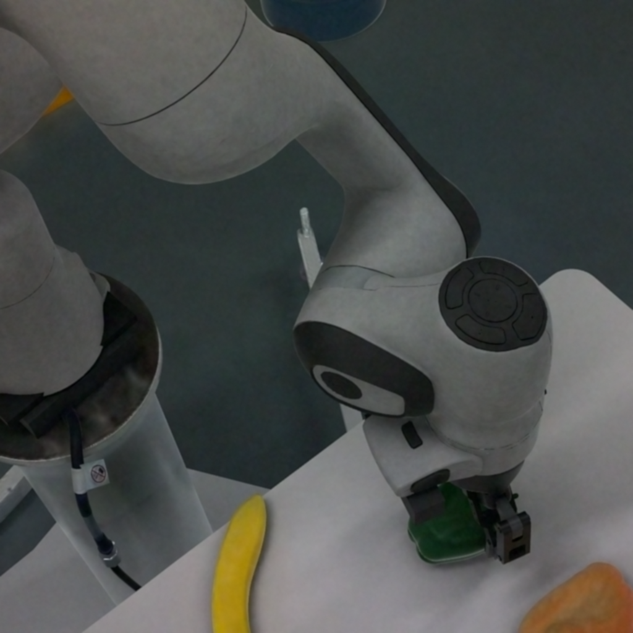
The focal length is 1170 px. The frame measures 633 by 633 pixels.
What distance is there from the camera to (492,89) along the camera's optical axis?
2.410 meters

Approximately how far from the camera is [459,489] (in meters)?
1.015

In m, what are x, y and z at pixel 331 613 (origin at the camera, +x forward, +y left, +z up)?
(1.032, -0.013, -0.262)

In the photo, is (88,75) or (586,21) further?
(586,21)

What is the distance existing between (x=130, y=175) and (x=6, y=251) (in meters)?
1.369

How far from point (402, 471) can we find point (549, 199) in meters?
1.488

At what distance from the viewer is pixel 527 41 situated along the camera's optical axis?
247.5 centimetres

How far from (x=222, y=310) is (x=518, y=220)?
588 millimetres

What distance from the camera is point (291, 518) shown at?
1.082 m

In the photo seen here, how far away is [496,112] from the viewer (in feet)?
7.798

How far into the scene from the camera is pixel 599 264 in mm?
2162

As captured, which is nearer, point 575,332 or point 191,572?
point 191,572

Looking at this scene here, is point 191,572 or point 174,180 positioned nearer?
point 174,180

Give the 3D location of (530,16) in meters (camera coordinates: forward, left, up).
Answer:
(2.512, -0.460, 0.644)

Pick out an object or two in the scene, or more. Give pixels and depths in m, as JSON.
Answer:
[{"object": "yellow banana", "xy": [230, 578], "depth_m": 1.024}]

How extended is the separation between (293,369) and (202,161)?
1.447 metres

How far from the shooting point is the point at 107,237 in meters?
2.284

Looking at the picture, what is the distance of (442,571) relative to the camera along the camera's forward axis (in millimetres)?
1044
